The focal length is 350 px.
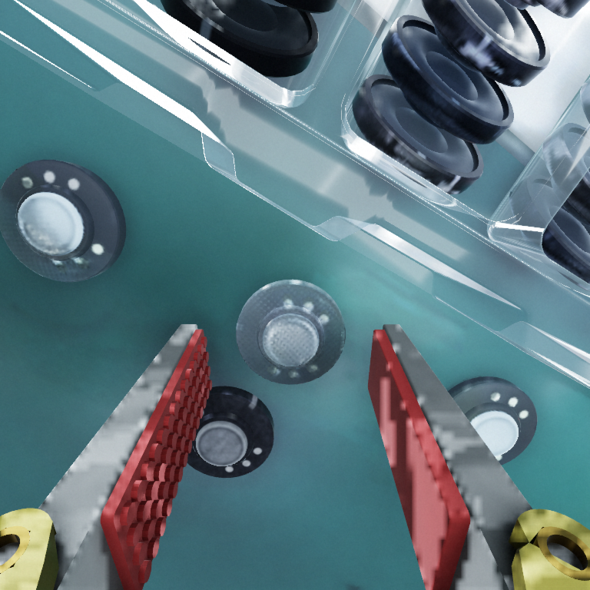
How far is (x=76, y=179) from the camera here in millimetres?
102

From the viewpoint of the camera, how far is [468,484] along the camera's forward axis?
0.182ft

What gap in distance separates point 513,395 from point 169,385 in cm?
11.3

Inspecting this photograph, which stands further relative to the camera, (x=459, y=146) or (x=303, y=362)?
(x=303, y=362)

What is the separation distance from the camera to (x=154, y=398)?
0.242 feet

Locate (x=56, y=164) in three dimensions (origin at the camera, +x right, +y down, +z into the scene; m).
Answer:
(-0.068, -0.037, 0.101)

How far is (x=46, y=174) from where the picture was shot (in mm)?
101

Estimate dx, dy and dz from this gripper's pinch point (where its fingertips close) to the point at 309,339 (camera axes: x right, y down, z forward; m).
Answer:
(0.006, -0.005, 0.004)

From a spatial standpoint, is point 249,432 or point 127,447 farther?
point 249,432

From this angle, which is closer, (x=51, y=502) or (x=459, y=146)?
(x=51, y=502)

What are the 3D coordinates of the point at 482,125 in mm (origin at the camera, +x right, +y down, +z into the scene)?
(40, -36, 75)

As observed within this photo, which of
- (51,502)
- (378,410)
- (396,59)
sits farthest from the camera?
(378,410)

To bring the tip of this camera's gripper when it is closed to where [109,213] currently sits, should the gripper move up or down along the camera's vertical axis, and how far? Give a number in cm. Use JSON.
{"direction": "up", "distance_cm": 4.3}

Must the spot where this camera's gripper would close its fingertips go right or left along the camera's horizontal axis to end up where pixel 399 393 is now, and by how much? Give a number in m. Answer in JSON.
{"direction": "right", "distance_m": 0.024}

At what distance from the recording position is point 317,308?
0.370 feet

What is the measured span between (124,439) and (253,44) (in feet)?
0.264

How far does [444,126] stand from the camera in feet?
0.248

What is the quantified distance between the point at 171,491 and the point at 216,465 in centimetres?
5.7

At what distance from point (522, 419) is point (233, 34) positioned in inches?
5.65

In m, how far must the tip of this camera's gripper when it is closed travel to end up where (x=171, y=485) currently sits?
0.046

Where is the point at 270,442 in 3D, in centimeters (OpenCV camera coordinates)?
(-0.9, 5.3, 12.7)

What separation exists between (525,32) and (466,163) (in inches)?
1.30

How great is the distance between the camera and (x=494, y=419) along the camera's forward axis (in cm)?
12.0

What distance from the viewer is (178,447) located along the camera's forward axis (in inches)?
3.12

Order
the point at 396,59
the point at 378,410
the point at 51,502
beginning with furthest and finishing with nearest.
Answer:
the point at 378,410, the point at 396,59, the point at 51,502

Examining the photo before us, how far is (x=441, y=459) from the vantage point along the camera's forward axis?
0.061 m

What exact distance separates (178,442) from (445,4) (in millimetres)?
108
